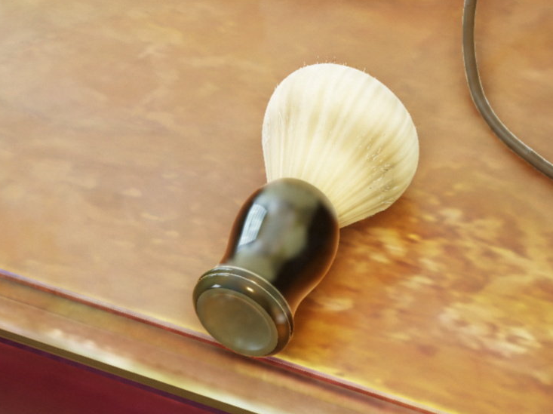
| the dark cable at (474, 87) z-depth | 40.5 inches. |
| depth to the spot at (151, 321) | 37.9 inches. |
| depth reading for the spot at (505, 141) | 39.8 inches. |
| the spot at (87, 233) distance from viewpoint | 39.2 inches. |
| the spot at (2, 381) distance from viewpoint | 40.4 inches. |
